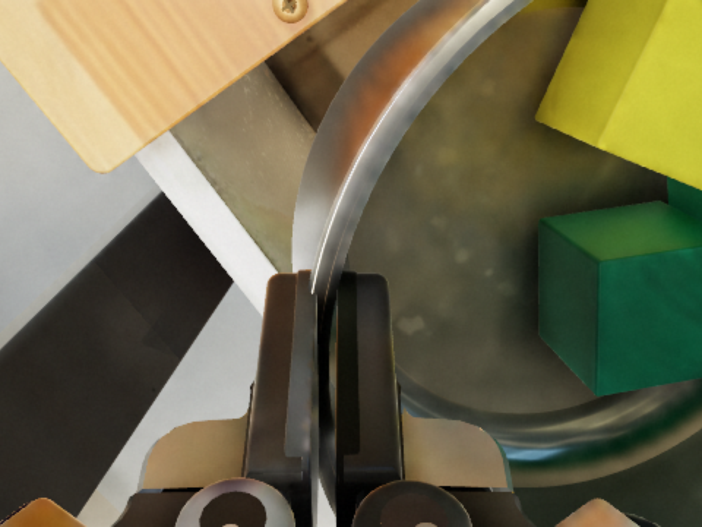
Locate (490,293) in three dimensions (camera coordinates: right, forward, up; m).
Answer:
(0.032, 0.184, -0.007)

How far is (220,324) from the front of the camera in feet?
3.057

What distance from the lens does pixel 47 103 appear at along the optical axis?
0.577 ft

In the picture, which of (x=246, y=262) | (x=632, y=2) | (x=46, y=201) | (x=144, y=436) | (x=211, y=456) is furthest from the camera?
(x=144, y=436)

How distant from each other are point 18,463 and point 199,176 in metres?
0.216

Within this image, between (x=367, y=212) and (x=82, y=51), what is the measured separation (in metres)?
0.069

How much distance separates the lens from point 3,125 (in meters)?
0.864

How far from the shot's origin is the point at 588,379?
0.163m

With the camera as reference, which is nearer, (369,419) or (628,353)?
(369,419)

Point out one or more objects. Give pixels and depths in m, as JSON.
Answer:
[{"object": "yellow cube", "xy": [641, 87], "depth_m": 0.140}, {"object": "green cube", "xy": [666, 278], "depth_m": 0.154}]

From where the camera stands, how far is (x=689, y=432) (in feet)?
0.636

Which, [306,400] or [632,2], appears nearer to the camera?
[306,400]

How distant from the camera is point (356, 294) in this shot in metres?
0.109

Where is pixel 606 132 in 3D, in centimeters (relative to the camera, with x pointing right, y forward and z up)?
(4.5, 14.2, 2.3)

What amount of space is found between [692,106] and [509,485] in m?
0.088

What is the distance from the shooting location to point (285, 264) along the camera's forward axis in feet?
0.678

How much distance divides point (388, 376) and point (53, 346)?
33.1 cm

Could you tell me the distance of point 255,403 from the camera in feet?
0.308
